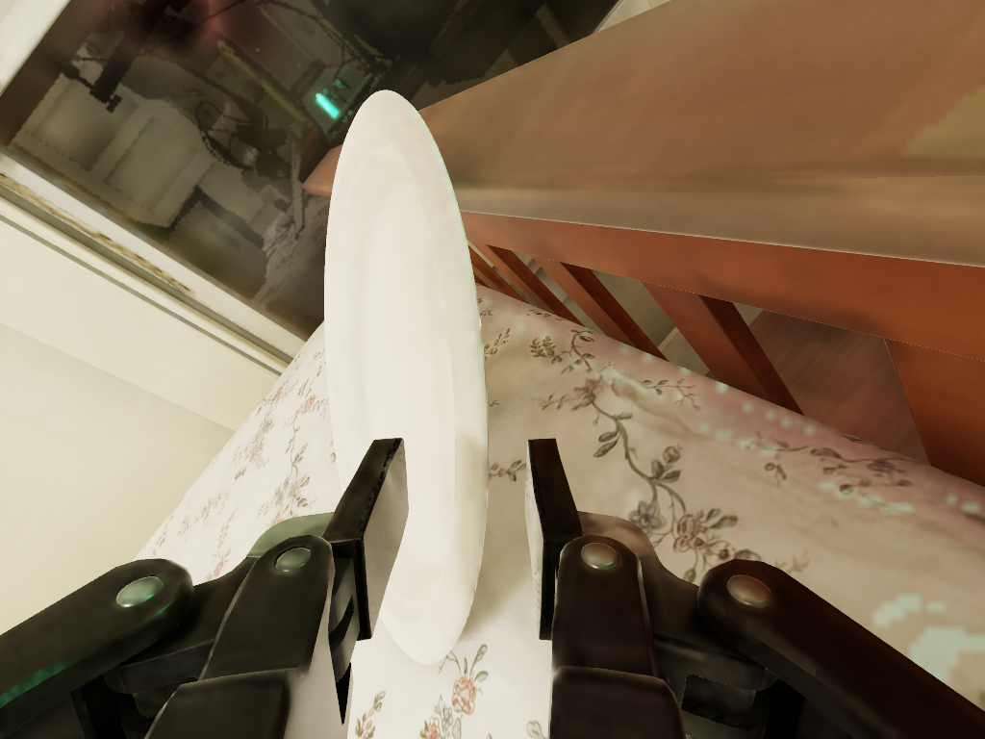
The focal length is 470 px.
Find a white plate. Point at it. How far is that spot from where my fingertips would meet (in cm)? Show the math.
Where the fingertips would meet: pixel (465, 475), depth ~ 11.4 cm
White plate: pixel (397, 372), depth ~ 24.8 cm
Forward = object depth - fingertip depth = 24.8 - 11.4 = 13.4 cm
Right of the fingertips ~ -4.3 cm
Down from the fingertips ~ -2.4 cm
Distance = sqrt(forward**2 + right**2 + down**2) = sqrt(13.4**2 + (-4.3)**2 + (-2.4)**2) = 14.3 cm
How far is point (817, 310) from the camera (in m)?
0.144
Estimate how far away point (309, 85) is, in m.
0.663
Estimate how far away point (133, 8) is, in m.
0.567
